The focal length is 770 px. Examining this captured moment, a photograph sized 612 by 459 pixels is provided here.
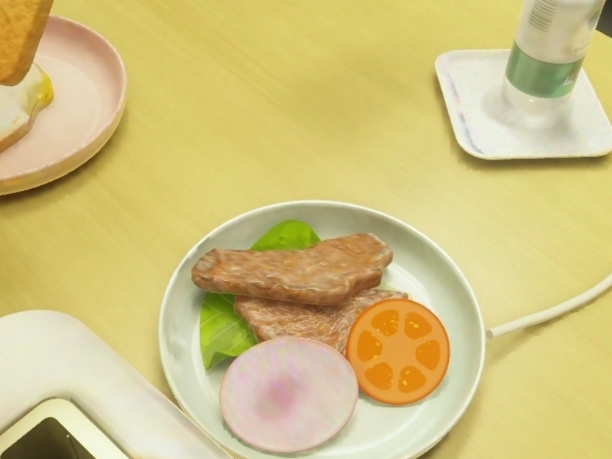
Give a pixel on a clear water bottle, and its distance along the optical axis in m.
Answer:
(543, 58), 0.633 m

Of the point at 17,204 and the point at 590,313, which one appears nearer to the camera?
the point at 590,313

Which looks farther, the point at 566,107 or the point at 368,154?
the point at 566,107

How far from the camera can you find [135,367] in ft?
1.650

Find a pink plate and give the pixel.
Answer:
(91,84)

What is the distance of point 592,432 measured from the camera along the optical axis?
48.6 cm

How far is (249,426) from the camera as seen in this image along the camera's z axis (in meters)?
0.467

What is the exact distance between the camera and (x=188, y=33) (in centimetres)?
73.7

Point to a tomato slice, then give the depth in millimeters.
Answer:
(407, 371), 491 millimeters

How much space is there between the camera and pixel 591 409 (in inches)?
19.56

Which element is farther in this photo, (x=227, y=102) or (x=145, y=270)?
(x=227, y=102)

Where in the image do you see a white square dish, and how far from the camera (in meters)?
(483,135), 0.660 meters

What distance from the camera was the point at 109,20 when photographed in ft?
2.442

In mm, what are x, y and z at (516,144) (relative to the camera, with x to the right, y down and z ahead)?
(180, -73, 655)

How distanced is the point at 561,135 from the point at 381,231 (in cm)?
21.1

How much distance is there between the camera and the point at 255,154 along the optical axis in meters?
0.636

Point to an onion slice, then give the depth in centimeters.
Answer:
[258,386], 47.8 centimeters

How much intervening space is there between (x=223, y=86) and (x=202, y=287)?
0.797ft

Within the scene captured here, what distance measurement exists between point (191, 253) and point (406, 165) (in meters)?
0.206

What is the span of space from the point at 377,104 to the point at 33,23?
37.0 centimetres

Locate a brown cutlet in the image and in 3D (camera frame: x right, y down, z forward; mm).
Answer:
[351, 263], at (31, 24, 527)

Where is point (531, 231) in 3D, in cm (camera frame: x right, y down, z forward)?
(17.6, 0.2, 59.5)

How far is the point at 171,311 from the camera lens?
510mm
